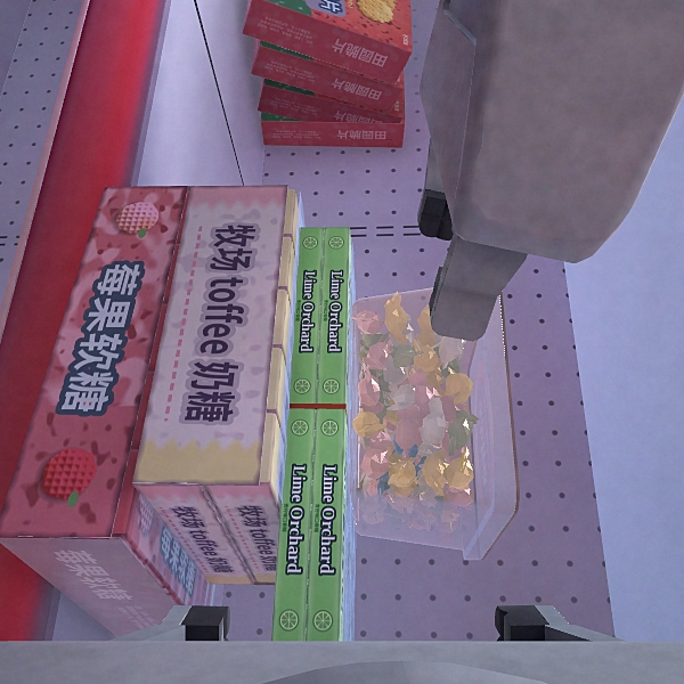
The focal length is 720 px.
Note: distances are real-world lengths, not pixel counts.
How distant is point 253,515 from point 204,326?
0.214ft

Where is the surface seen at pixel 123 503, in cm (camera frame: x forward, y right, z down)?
(21.6, -6.6, 4.9)

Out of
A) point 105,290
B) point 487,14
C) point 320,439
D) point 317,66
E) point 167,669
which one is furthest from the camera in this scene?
point 317,66

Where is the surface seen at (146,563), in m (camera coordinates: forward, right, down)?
(0.231, -0.063, 0.071)

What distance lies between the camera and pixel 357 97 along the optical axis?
0.66 metres

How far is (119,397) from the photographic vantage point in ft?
0.78

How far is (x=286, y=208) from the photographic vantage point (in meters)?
0.27

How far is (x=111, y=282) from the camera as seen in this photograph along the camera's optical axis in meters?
0.27

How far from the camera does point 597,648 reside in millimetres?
134

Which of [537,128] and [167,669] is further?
[537,128]

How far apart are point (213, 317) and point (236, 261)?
25 mm

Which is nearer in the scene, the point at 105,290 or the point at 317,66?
the point at 105,290

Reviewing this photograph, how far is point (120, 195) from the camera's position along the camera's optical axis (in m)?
0.29

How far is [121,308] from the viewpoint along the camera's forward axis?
0.26 m

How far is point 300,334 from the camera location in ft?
0.84

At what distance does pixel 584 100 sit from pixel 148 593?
0.691 ft

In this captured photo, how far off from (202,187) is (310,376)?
0.09 m
